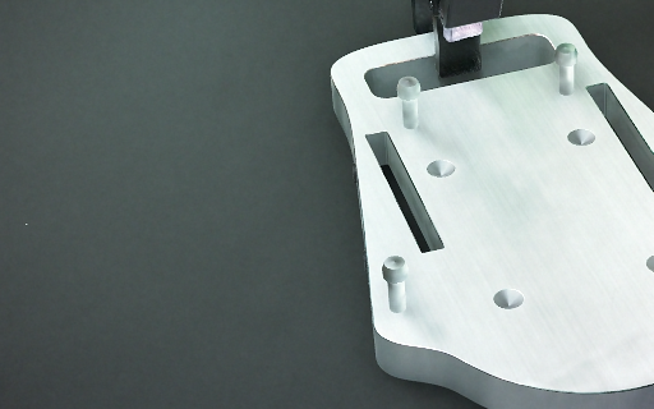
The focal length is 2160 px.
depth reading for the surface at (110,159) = 107.0cm
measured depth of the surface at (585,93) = 104.8cm
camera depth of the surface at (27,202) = 104.6cm
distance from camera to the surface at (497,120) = 103.6cm
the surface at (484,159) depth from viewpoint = 101.3cm
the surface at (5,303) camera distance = 98.8cm
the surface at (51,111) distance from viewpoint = 110.6cm
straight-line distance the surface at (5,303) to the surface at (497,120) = 24.9cm
